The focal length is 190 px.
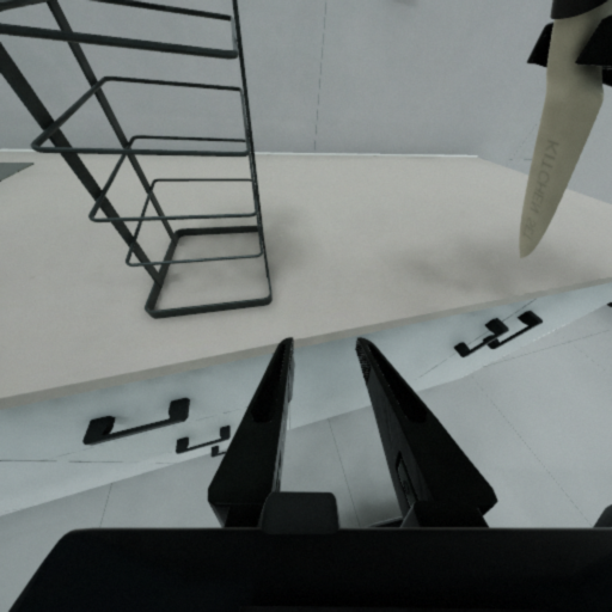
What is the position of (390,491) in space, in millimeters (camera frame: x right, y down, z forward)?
(307, 678, 697)

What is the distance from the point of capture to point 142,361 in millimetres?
146

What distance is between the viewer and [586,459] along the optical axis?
80.0 centimetres

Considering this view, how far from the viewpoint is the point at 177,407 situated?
0.776 ft

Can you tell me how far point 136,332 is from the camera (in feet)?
0.528

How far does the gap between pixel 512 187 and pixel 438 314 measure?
57.5cm

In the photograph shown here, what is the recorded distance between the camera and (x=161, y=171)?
15.78 inches

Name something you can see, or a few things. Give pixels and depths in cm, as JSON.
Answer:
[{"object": "dark grey dish rack", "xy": [26, 31], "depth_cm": 6.9}, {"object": "drawer", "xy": [157, 445], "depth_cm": 38.7}]

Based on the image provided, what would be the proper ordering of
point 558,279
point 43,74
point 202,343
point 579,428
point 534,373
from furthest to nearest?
point 534,373
point 579,428
point 43,74
point 558,279
point 202,343

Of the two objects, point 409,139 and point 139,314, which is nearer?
point 139,314

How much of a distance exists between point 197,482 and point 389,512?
2.229 feet

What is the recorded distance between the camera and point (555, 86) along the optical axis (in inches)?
3.46

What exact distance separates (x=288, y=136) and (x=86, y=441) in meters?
0.711

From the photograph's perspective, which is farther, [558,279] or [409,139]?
[409,139]

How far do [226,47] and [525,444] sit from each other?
1.631 meters

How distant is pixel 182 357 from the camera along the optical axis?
150mm

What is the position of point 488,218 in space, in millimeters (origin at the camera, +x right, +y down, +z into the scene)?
(341, -164, 357)

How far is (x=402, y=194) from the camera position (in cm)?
40.7
